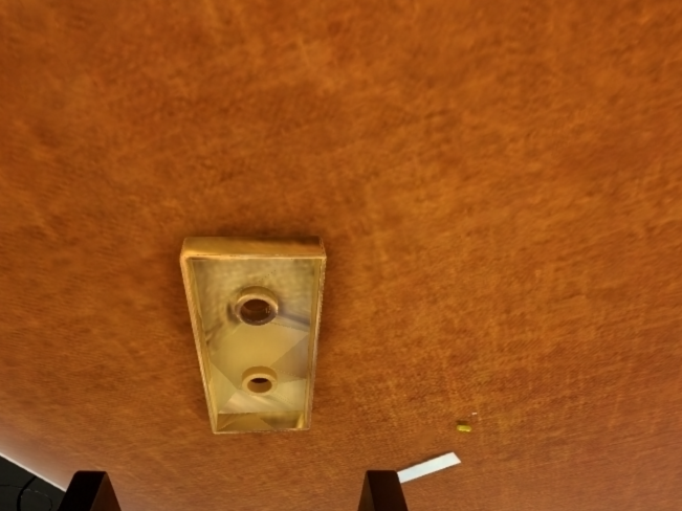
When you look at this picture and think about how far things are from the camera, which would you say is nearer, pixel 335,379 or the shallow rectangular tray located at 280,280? the shallow rectangular tray located at 280,280
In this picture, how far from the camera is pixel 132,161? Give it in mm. 96 mm
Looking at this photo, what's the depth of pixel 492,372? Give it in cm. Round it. 17 cm
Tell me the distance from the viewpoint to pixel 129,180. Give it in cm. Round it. 10 cm
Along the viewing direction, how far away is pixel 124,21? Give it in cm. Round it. 8 cm
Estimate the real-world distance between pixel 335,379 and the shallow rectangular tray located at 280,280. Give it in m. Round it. 0.06 m
